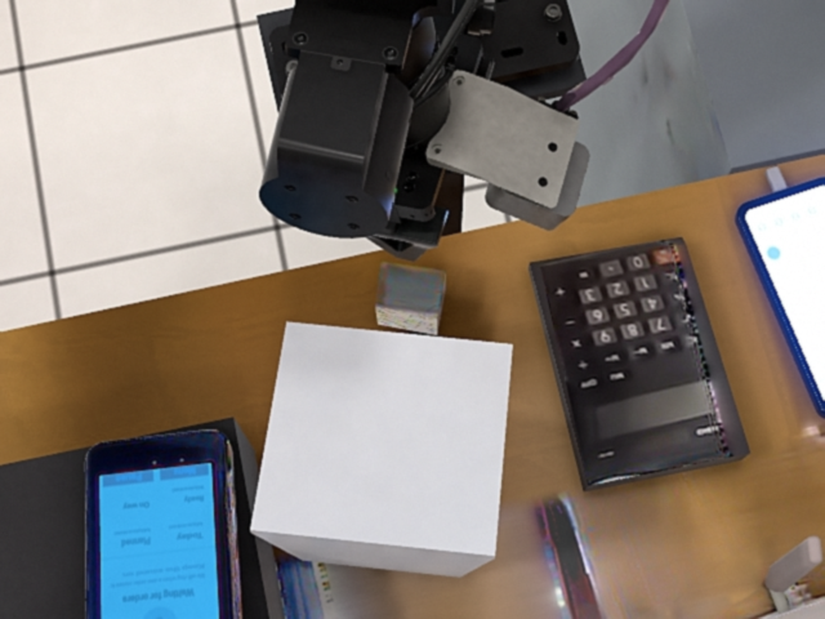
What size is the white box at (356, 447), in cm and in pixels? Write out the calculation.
Actual size ≈ 12.8 cm
Edge pixels: (265, 438), (502, 462)
Size in the image = √((502 - 265)² + (462 - 438)²) = 238 px
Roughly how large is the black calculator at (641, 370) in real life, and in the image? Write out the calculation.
Actual size ≈ 15.2 cm
Edge pixels: (611, 249), (667, 475)
Size in the image = √((667 - 611)² + (475 - 249)²) = 233 px
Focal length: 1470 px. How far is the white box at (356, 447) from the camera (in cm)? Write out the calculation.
Depth = focal length · actual size / size in the image = 1470 · 12.8 / 238 = 79.1 cm
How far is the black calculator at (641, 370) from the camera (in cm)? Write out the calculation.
Depth = focal length · actual size / size in the image = 1470 · 15.2 / 233 = 95.9 cm
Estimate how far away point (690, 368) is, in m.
0.928
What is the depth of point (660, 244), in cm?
96.0
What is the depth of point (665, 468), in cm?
90.9
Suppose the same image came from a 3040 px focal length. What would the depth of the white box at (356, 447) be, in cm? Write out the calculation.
Depth = focal length · actual size / size in the image = 3040 · 12.8 / 238 = 163.5 cm
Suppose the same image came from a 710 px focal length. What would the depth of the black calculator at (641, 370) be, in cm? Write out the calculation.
Depth = focal length · actual size / size in the image = 710 · 15.2 / 233 = 46.3 cm
